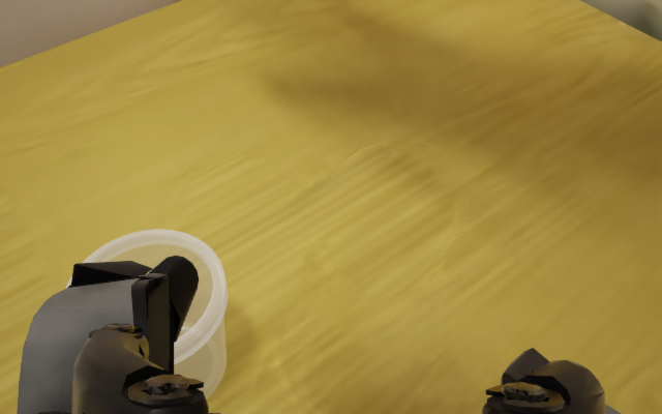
1. Camera-to-spot at pixel column 24, row 373 range? In inches, please. Number only.
4.2
2. Camera-to-spot at pixel column 29, row 370 range? In inches, please. Number only.
4.2
3. Camera-to-spot at pixel column 566, row 380 range? In inches, please. Number only.
3.1
4. Camera-to-spot at pixel column 54, row 387 range? In inches, please. Number only.
4.3
5. Camera-to-spot at pixel column 171, row 278 range? In inches, please. Number only.
5.3
6. Camera-to-spot at pixel column 122, row 307 range? In inches, please. Number only.
4.5
7. Find the distance between the spot at pixel column 87, row 365 and the camera. In inches, please. Number only.
3.4
